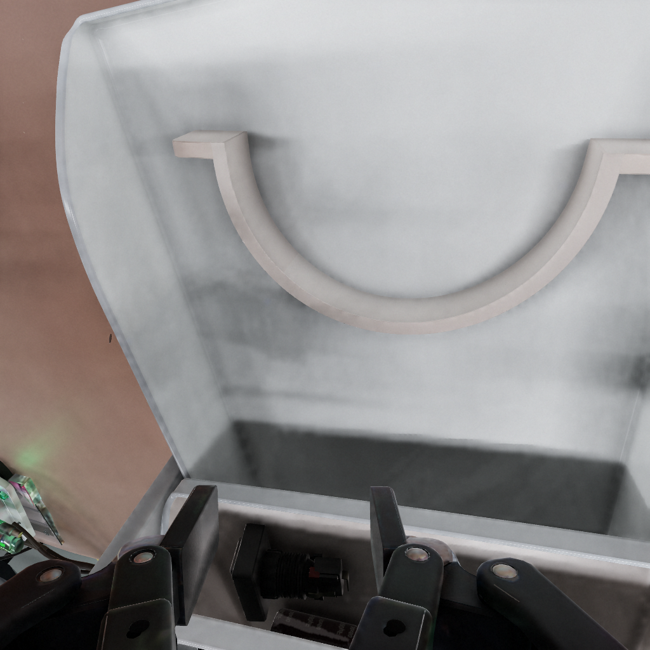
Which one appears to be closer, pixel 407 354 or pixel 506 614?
pixel 506 614

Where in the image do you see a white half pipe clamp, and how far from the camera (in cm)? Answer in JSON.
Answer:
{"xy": [243, 187], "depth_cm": 21.8}

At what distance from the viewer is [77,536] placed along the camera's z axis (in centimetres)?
79.0

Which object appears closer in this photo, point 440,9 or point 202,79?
point 440,9

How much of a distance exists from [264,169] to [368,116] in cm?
5.7

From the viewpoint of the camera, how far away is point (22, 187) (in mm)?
406

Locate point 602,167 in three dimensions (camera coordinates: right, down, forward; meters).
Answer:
(0.099, -0.057, 0.165)

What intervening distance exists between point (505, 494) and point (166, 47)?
1.044 ft

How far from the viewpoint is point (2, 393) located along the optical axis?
612mm

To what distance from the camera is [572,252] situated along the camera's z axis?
184 mm

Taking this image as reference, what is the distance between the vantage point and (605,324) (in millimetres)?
222

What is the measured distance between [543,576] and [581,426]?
18.6 cm

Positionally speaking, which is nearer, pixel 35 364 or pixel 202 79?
pixel 202 79

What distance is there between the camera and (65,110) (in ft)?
0.642

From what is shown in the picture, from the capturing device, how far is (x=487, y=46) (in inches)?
6.88

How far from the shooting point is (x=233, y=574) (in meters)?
0.253

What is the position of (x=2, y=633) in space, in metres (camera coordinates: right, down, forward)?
(-0.061, 0.058, 0.087)

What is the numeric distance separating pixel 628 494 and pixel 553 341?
0.333 feet
